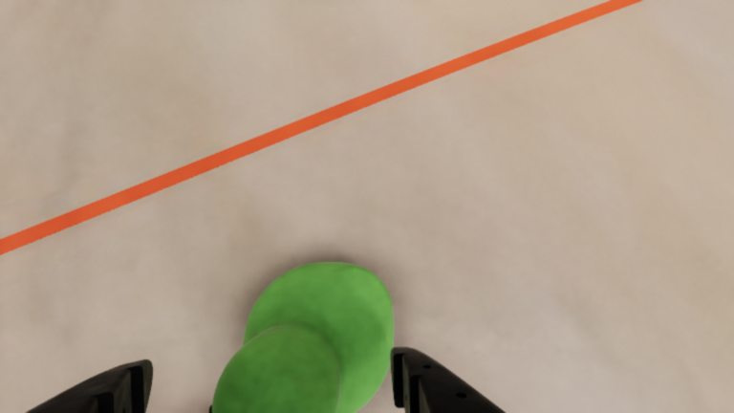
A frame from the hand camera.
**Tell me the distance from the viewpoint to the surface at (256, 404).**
around 51 mm

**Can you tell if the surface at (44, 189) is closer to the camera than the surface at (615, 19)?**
yes

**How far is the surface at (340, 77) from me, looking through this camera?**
around 112 mm

